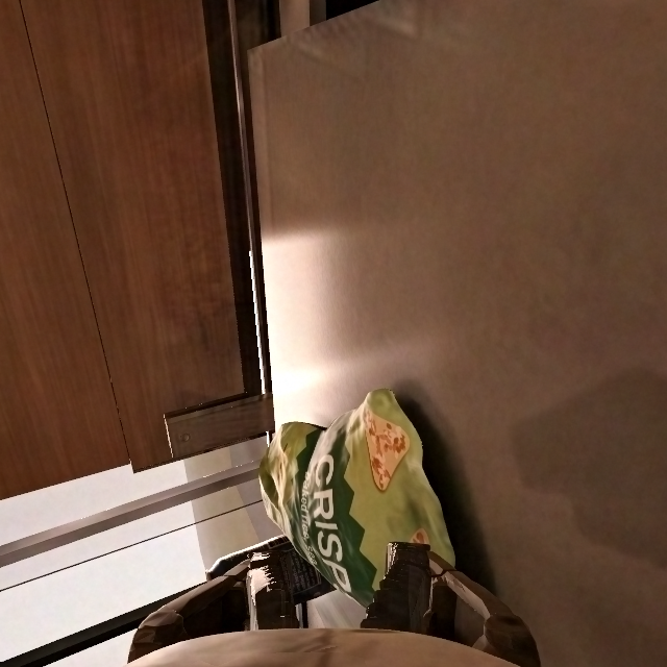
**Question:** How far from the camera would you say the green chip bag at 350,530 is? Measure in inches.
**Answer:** About 11.1 inches from the camera.

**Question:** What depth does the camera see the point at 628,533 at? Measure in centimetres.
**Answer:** Looks like 16.7 centimetres.

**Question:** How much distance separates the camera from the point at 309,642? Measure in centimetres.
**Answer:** Estimated at 6.1 centimetres.

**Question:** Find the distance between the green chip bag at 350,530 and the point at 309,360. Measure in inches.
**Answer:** Roughly 7.1 inches in a straight line.

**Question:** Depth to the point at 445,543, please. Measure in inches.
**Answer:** About 9.5 inches.

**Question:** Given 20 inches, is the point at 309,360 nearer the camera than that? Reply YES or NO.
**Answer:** YES

